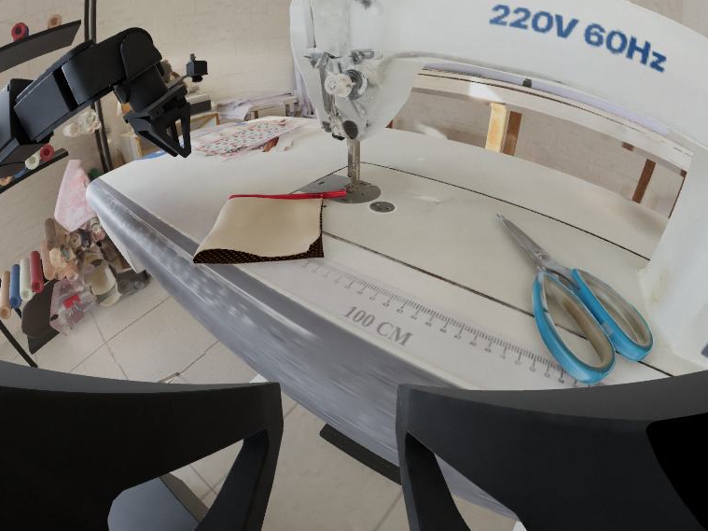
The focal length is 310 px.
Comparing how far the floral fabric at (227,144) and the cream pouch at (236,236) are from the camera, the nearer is the cream pouch.
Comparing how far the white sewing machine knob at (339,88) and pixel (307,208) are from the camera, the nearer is the white sewing machine knob at (339,88).
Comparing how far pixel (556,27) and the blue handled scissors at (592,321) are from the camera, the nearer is pixel (556,27).
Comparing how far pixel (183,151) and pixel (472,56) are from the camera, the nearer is pixel (472,56).
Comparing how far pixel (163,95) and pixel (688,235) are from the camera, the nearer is pixel (688,235).
